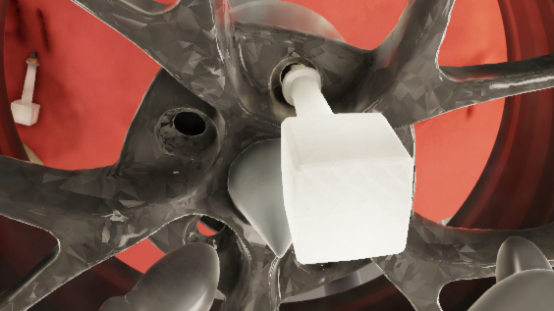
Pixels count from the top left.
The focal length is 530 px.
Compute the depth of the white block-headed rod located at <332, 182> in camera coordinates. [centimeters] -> 17.8 centimeters
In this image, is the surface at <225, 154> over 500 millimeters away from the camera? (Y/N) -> N
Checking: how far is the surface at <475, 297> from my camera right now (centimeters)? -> 38.1 centimeters
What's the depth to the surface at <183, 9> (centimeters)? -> 23.5 centimeters
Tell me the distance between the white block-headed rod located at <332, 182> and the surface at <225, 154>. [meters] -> 0.124 meters
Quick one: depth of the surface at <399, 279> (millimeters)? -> 291 millimeters
